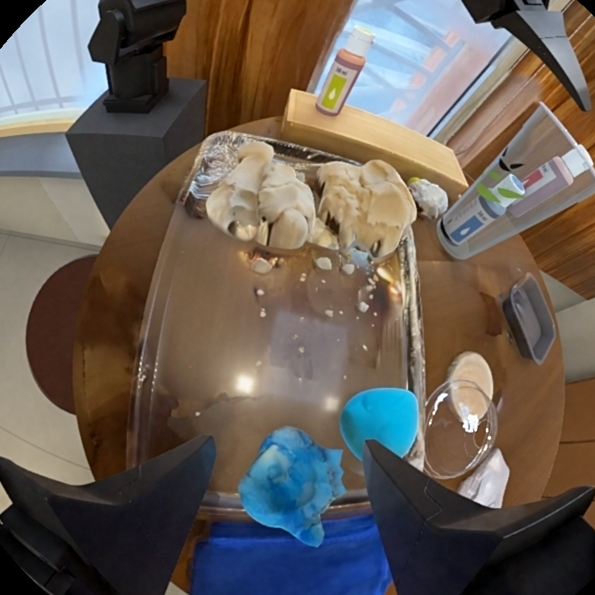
For this image, determine the depth of the white dough at (234,197). Answer in inches. Leave out the unit.
6.9
How much farther than the small bottle at (334,98) is the grey plastic container at (533,323) from the camera? Answer in inches. Leave out the unit.
2.1
Determine the distance from the white dough at (234,197) to point (15,372). Answer in inches. Leave out the unit.
47.2
Please tell me the depth of point (168,323) as seen from the camera. Answer in inches. Leave out the unit.
6.5
Depth estimate for point (89,144), please. Answer in inches. Leave out the unit.
8.7
I'd like the distance from the camera to point (509,307). Answer in inches. Leave out the unit.
10.0
So how far away from us is point (66,457) in this picture? Answer in inches. Leave out the unit.
23.8
